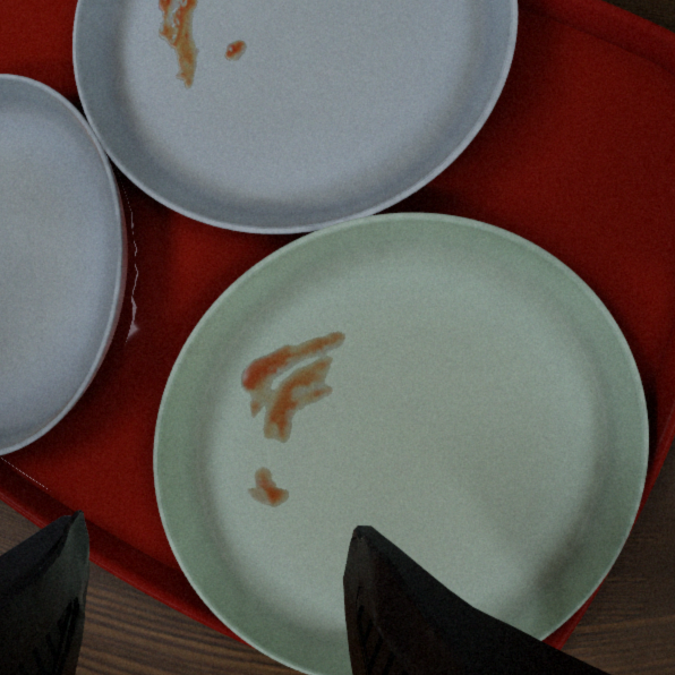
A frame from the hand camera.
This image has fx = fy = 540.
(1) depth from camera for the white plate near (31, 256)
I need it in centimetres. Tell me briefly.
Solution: The depth is 21.7 cm.
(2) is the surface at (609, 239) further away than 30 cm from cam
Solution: no
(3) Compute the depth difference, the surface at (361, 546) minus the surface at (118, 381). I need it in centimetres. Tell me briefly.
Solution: -13.0 cm, approximately.
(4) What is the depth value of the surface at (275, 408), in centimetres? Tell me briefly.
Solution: The camera is 20.9 cm from the surface at (275, 408).
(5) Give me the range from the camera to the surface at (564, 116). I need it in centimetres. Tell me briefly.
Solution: 19.5 cm, roughly.
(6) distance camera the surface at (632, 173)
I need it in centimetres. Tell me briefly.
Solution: About 19.4 cm.
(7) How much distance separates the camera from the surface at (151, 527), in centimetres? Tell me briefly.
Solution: It's about 21.7 cm away.
